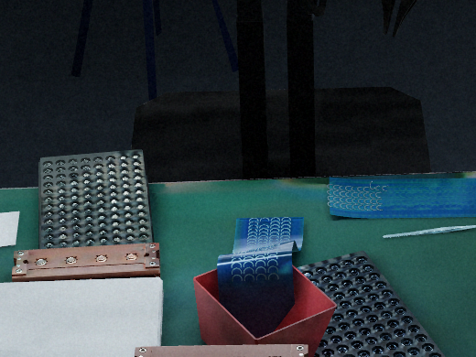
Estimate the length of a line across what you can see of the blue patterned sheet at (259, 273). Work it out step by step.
Actual size ~ 9.6 cm
Edge pixels: (217, 268), (292, 278)
Size in the image = sqrt((292 - 217)**2 + (278 - 268)**2) = 76 px
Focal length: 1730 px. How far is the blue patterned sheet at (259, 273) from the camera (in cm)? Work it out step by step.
Distance = focal length * actual size / size in the image = 1730 * 9.6 / 76 = 218.5 cm
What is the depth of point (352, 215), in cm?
240.8
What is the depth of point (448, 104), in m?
4.102
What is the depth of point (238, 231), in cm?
238.7
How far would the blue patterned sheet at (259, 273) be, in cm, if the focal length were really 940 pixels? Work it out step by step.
Distance = focal length * actual size / size in the image = 940 * 9.6 / 76 = 118.7 cm
